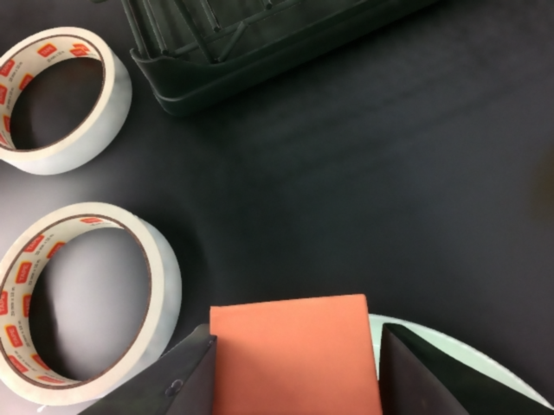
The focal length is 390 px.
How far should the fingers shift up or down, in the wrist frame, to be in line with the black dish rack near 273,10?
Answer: Up: 11.4 cm
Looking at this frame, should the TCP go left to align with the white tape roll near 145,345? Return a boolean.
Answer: True
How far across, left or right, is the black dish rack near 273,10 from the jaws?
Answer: Left: 0.5 cm
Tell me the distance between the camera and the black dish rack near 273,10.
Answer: Approx. 19.3 cm
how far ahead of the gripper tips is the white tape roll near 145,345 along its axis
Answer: Approx. 6.2 cm
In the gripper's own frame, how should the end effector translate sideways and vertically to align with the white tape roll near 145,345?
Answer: Left: 6.0 cm and down: 3.4 cm
